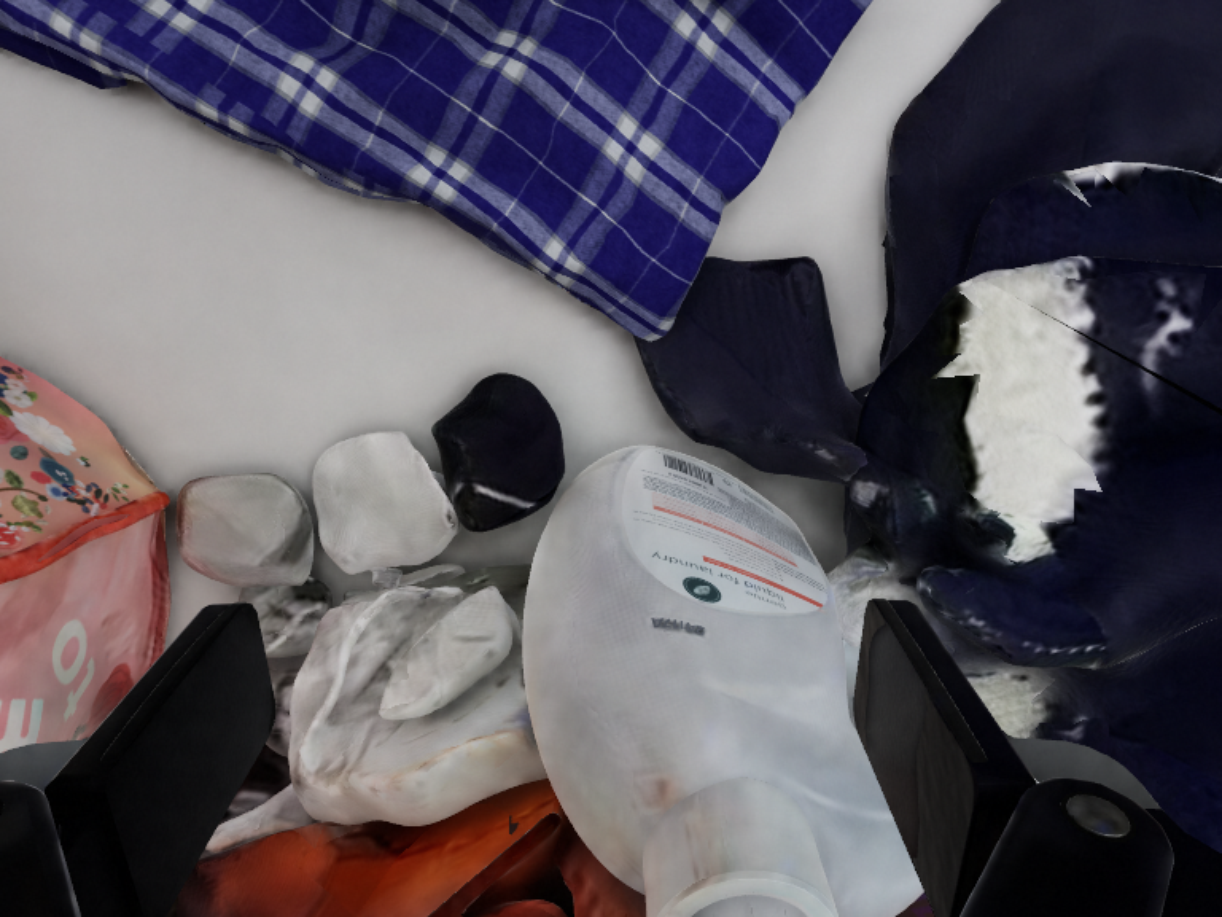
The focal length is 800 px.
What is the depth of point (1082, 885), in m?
0.06
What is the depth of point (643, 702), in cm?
27.8
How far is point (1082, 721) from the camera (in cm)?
40.2
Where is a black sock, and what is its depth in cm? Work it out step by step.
Position in the image: (497, 484)
Edge pixels: (478, 382), (523, 517)
Span in the image = sqrt((523 - 478)^2 + (517 - 382)^2) = 142 px
Real span ≈ 7.8 cm
Distance = focal length * real span / span in the image = 800 * 7.8 / 142 = 43.9 cm
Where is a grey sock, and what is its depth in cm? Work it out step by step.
Position in the image: (261, 521)
Edge pixels: (177, 530), (313, 530)
Span in the image = 313 - 177 = 136 px
Real span ≈ 7.5 cm
Distance = focal length * real span / span in the image = 800 * 7.5 / 136 = 44.1 cm
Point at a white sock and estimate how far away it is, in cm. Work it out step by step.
Position in the image: (366, 503)
Edge pixels: (324, 451), (429, 560)
Span in the image = sqrt((429 - 324)^2 + (560 - 451)^2) = 151 px
Real span ≈ 8.9 cm
Distance = focal length * real span / span in the image = 800 * 8.9 / 151 = 47.2 cm
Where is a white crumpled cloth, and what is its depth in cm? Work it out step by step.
Position in the image: (385, 745)
Edge pixels: (386, 592), (427, 824)
Span in the image = sqrt((427 - 386)^2 + (824 - 592)^2) = 236 px
Real span ≈ 11.1 cm
Distance = focal length * real span / span in the image = 800 * 11.1 / 236 = 37.6 cm
